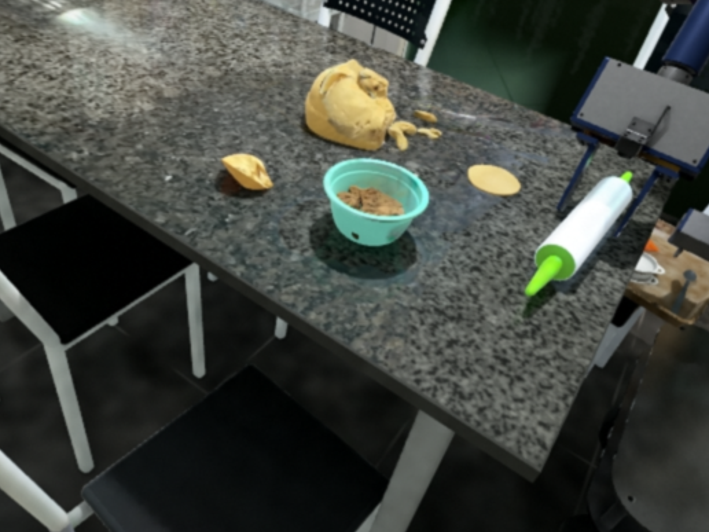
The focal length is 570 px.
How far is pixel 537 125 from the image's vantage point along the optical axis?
96.7 cm

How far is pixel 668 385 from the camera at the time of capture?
1.036m

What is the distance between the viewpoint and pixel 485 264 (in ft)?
2.172

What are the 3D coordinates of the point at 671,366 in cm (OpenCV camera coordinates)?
(58.7, 18.5, 107.3)

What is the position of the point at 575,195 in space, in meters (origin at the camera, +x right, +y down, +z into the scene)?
(0.313, -0.100, 0.812)

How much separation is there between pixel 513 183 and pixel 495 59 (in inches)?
65.32

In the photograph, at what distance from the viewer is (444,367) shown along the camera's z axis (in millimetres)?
537

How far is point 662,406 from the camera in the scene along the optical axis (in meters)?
0.997

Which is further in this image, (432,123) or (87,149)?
(432,123)

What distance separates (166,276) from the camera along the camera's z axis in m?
1.000

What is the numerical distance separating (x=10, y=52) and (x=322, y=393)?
2.993 ft

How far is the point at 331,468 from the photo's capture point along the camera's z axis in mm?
777

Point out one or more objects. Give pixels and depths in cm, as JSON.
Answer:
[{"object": "teal bowl", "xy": [418, 194], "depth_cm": 64.9}, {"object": "yellow dough disc", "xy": [495, 182], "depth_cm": 79.8}, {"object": "white cylinder", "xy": [588, 217], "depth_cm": 68.2}]

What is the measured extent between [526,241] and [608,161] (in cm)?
30.6

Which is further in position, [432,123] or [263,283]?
[432,123]

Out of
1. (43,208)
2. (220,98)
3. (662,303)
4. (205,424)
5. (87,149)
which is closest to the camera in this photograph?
(87,149)

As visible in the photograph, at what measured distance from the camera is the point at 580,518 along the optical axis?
41.31 inches

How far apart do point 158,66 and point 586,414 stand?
1.235 meters
